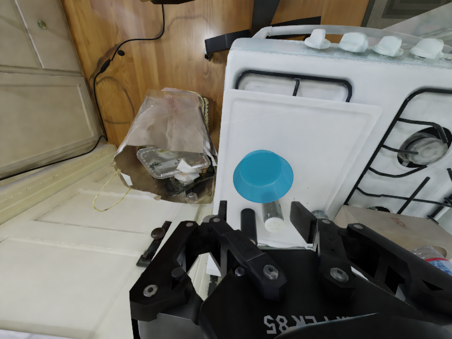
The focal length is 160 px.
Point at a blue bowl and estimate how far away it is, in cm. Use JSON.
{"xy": [259, 172], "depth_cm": 36.8}
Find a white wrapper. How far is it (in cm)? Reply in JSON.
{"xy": [186, 169], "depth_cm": 59.4}
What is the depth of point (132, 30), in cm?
106.0
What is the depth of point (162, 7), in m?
0.870
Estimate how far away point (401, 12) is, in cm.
88.5
